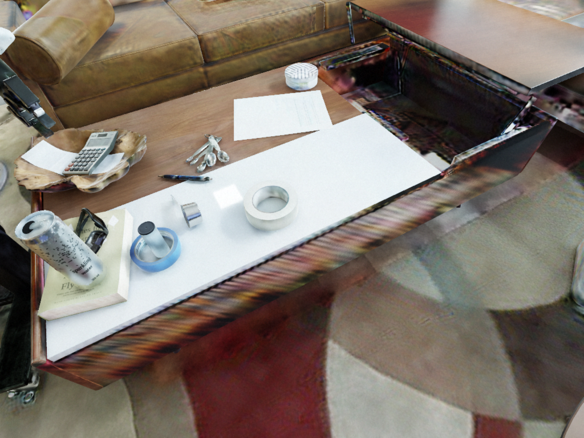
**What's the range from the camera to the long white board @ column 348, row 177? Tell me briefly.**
Estimated at 0.755 metres.

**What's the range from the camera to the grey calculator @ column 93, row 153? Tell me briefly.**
Estimated at 0.792 metres.

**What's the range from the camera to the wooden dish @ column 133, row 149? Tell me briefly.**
Estimated at 0.820 metres.

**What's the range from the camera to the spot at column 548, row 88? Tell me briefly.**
Estimated at 1.144 metres.

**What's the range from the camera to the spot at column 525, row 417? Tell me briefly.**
Estimated at 0.773 metres.

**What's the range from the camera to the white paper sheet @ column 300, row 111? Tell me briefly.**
Estimated at 0.945 metres.

